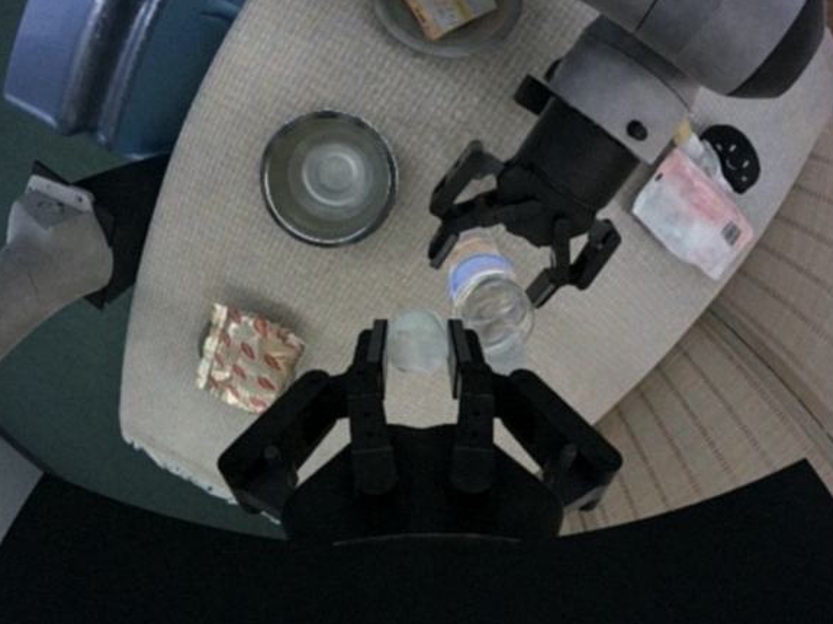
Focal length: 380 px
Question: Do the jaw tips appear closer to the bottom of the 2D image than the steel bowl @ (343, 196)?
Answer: yes

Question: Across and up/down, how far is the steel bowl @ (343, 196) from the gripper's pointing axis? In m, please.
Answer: 0.076 left / 0.020 up

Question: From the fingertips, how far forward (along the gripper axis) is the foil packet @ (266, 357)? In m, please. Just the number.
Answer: 0.179

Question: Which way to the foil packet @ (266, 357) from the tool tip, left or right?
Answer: left

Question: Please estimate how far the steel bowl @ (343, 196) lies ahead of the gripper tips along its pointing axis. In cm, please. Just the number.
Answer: 24.1

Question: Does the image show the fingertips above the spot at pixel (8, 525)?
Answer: yes

